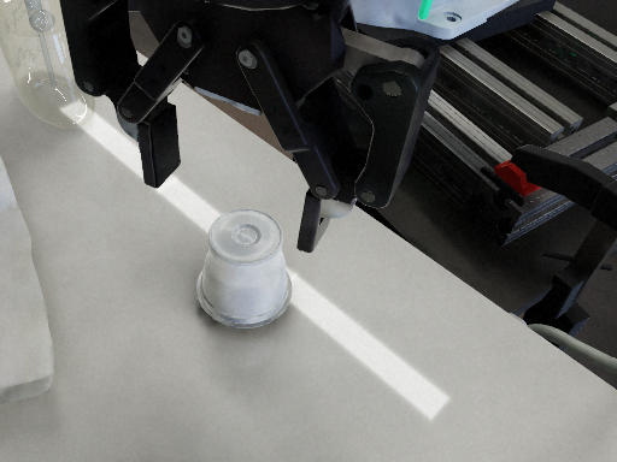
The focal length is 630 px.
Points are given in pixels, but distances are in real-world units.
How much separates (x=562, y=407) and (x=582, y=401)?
12 mm

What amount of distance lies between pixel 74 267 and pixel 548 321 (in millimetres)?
325

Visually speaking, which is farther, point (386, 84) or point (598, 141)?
point (598, 141)

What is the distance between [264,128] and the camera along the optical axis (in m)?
1.78

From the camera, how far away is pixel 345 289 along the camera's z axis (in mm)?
356

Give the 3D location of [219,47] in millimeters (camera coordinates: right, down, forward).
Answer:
(-31, -64, 221)

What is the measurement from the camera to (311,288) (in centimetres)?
35.5

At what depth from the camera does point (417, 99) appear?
200mm

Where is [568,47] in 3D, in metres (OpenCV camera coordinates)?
(0.237, -0.168, 0.576)

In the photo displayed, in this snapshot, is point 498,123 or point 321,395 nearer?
point 321,395

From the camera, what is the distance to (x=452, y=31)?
51.9cm

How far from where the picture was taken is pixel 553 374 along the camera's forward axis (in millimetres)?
331

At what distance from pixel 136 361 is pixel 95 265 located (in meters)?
0.07

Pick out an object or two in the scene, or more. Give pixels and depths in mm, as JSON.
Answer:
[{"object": "small white cup", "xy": [251, 237], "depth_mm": 310}, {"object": "white power cord", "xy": [594, 354], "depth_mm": 350}]

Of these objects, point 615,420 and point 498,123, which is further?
point 498,123

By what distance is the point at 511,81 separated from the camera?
0.51 m

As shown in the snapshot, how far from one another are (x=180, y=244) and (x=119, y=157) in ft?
0.28

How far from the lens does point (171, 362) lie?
0.32m
